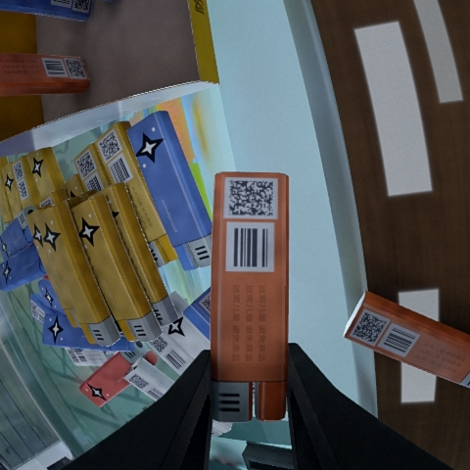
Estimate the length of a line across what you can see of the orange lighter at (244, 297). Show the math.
Physical size ≈ 2.4 cm
Edges: (210, 297), (288, 297)
Apparent size = 288 - 210 = 78 px
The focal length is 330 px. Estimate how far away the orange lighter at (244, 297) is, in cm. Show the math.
Depth = focal length × physical size / apparent size = 330 × 2.4 / 78 = 10.2 cm
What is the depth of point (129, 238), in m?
0.163
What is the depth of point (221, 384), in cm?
9.6
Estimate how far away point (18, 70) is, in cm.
12.4
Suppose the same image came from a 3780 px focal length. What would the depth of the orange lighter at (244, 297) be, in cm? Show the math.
Depth = focal length × physical size / apparent size = 3780 × 2.4 / 78 = 116.3 cm
